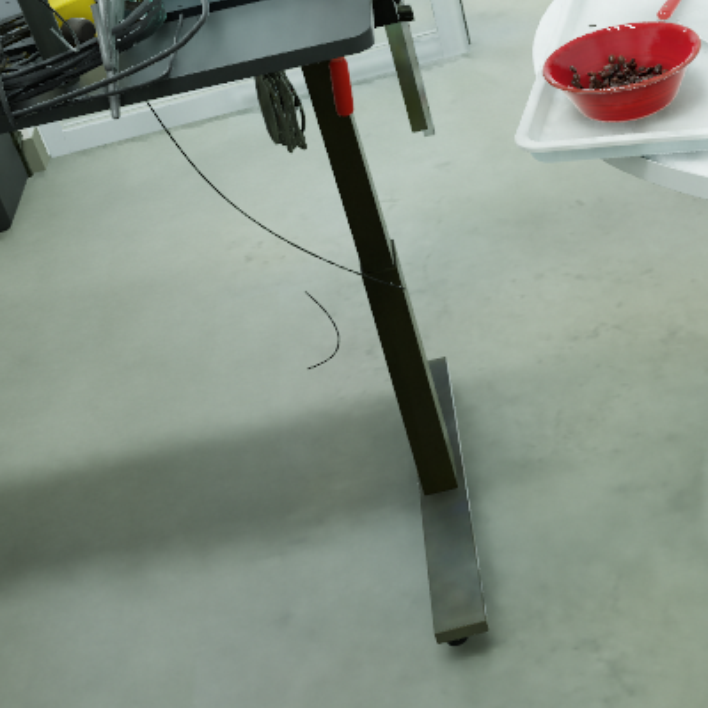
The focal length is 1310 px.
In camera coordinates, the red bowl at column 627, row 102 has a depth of 128cm.
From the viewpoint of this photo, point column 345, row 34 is 124cm away.
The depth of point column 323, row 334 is 248cm.
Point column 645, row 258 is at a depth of 241cm.
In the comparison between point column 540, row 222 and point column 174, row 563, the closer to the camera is point column 174, row 563.
